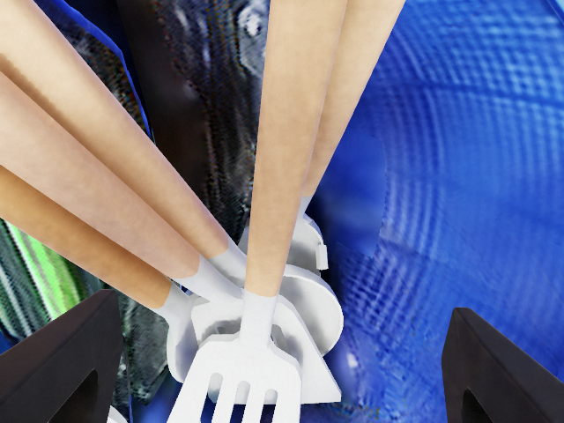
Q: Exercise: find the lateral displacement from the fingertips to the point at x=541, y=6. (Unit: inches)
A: right: 2.8in
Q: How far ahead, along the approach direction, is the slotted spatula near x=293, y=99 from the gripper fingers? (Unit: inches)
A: 2.4in
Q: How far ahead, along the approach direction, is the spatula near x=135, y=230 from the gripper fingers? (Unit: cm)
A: 6.3cm
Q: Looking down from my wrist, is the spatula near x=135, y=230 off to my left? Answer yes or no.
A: yes
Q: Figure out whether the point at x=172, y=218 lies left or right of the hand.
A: left
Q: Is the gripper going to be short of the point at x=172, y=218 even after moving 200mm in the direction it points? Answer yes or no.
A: no
